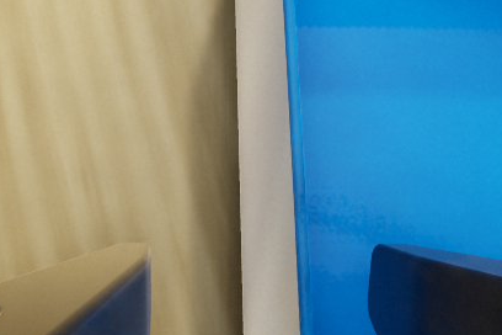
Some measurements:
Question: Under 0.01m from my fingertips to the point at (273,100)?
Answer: no

